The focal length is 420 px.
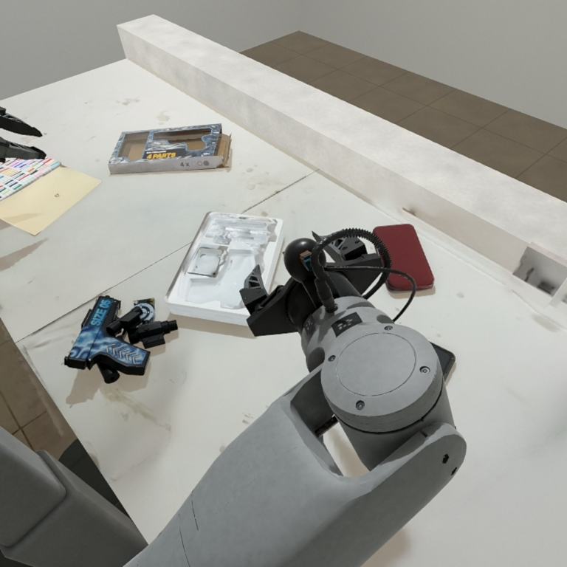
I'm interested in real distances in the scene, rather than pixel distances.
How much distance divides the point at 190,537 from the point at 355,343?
0.526 ft

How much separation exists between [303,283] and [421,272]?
0.43 meters

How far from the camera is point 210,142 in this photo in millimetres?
1013

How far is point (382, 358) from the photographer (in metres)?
0.27

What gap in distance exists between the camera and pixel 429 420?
0.839ft

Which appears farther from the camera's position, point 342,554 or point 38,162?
point 38,162

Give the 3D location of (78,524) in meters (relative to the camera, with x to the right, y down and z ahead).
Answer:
(-0.344, 0.405, 0.713)

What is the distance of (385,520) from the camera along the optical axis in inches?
9.85

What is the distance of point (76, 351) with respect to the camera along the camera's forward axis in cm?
61.4

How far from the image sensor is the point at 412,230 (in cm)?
80.4

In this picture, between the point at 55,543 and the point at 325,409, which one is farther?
the point at 55,543

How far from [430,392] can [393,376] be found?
0.02 meters

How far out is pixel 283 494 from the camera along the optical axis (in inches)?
9.90

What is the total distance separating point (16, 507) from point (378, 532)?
0.57 metres

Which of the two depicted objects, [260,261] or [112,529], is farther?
[112,529]

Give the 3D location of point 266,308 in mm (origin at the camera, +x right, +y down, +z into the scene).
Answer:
(-17, 25, 417)

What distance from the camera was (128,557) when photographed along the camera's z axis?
0.93 meters
